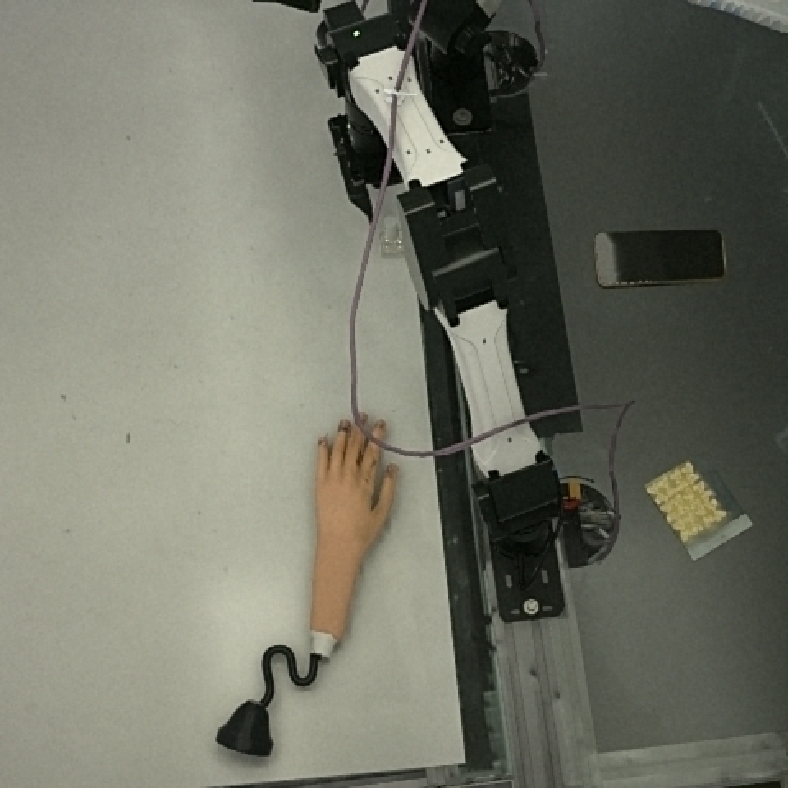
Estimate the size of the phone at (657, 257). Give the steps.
Physical span ≈ 15.4 cm
Opposite edges: (594, 260), (725, 255)
Span in pixels = √((725 − 594)² + (260 − 255)²) = 131 px
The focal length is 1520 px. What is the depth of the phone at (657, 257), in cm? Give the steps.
Depth = focal length × physical span / span in pixels = 1520 × 15.4 / 131 = 178.7 cm
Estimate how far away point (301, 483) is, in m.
1.705
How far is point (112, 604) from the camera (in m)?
1.655
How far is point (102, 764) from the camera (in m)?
1.591
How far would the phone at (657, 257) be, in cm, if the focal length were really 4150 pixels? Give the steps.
Depth = focal length × physical span / span in pixels = 4150 × 15.4 / 131 = 487.9 cm
